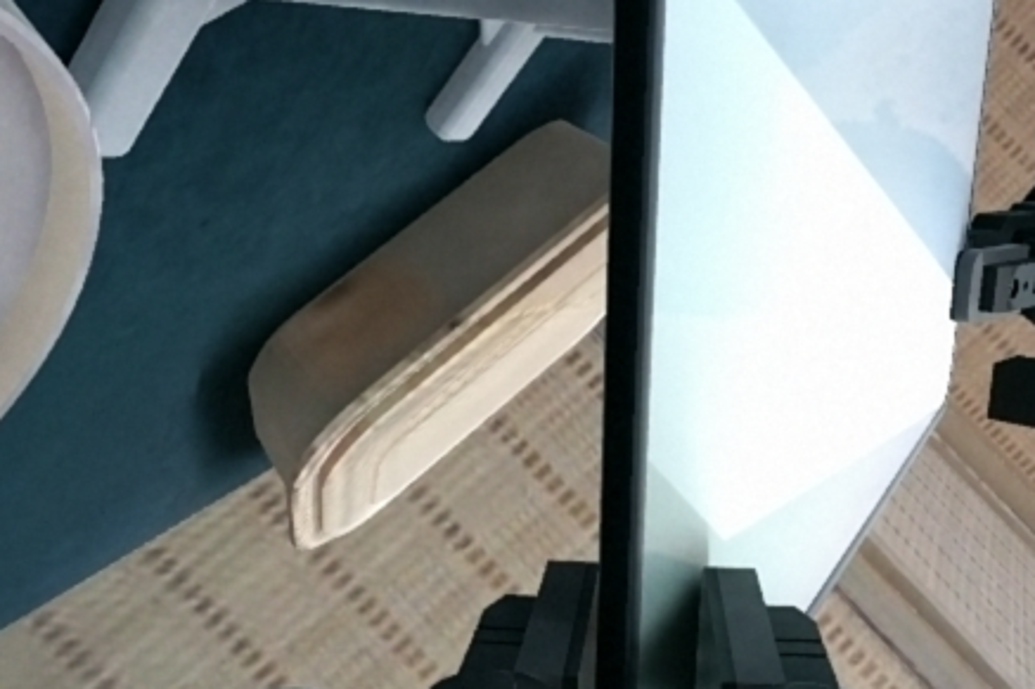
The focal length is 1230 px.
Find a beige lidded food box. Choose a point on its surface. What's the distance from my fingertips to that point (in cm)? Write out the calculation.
Where the fingertips would meet: at (647, 655), depth ≈ 15.5 cm
Beige lidded food box: at (434, 280), depth ≈ 39.6 cm
Forward = object depth − fingertip depth = 39.6 − 15.5 = 24.1 cm
Right of the fingertips ≈ -6.9 cm
Down from the fingertips ≈ -9.1 cm
Total distance = √(forward² + right² + down²) = √(24.1² + (-6.9)² + (-9.1)²) = 26.7 cm
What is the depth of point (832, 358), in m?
0.218
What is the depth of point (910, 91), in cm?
25.4
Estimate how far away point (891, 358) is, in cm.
28.2
